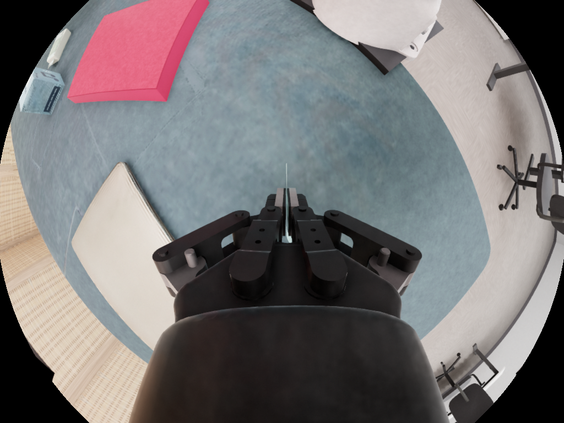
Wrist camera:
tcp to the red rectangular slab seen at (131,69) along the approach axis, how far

0.066 m

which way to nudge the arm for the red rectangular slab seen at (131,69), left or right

Left

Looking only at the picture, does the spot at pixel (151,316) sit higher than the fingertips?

No

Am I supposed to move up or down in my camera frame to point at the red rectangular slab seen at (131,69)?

Up

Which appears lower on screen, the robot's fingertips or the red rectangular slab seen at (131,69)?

The robot's fingertips

